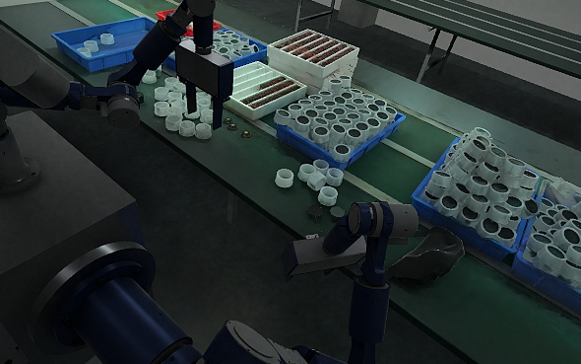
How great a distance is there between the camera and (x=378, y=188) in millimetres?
1440

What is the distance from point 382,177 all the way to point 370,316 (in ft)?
3.231

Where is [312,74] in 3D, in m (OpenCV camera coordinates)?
(0.112, -0.539, 1.848)

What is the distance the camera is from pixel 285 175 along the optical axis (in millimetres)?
1399

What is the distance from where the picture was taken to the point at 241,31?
2.479m

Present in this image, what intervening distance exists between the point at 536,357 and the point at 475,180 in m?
0.530

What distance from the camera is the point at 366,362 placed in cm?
60.9

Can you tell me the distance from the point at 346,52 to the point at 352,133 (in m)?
0.733

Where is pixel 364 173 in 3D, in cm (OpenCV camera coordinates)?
(30.2, -3.7, 150.2)

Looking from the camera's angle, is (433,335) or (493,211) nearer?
(433,335)

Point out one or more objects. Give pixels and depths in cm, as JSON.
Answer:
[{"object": "blue tray", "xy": [569, 296], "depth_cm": 112.7}, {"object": "black shoulder bag", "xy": [430, 256], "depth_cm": 109.8}, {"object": "white tray", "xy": [240, 92], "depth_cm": 175.7}, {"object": "cup", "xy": [494, 160], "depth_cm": 121.9}]

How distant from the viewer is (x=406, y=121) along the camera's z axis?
186.8 cm

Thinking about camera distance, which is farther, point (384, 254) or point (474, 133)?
point (474, 133)

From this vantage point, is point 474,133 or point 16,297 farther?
point 474,133

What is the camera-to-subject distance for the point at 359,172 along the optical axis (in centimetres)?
150.2

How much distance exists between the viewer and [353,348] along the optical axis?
0.611m

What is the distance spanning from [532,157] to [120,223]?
6.265ft

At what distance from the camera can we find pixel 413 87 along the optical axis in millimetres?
2191
